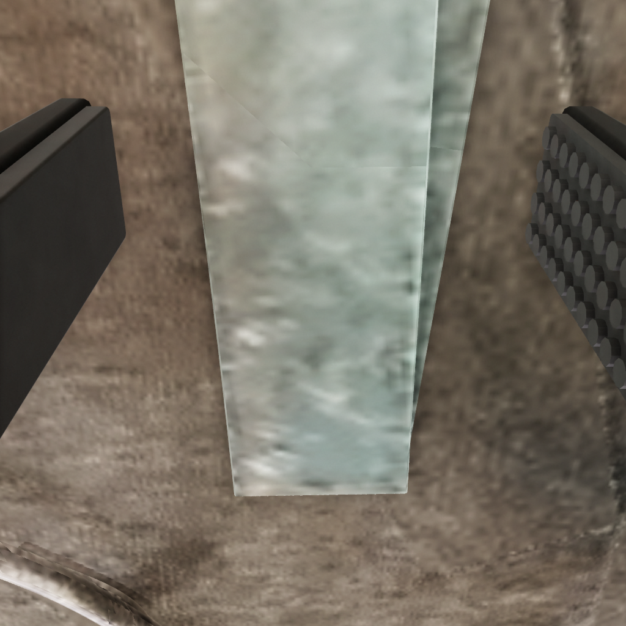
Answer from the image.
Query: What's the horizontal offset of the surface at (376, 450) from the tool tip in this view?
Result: The sideways correction needed to align the end effector with the surface at (376, 450) is 1.2 cm right.
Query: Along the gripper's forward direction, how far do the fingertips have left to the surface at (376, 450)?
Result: To be level with the surface at (376, 450), the gripper must still advance 0.9 cm.
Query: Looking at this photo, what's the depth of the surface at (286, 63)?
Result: The surface at (286, 63) sits 11.0 cm from the camera.
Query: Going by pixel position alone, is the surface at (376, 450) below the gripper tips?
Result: Yes.
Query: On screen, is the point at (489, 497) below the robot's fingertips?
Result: Yes.
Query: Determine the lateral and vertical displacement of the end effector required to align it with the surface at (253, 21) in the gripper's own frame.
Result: To center the surface at (253, 21) on the tool axis, the gripper moves 1.1 cm left and 1.9 cm up.
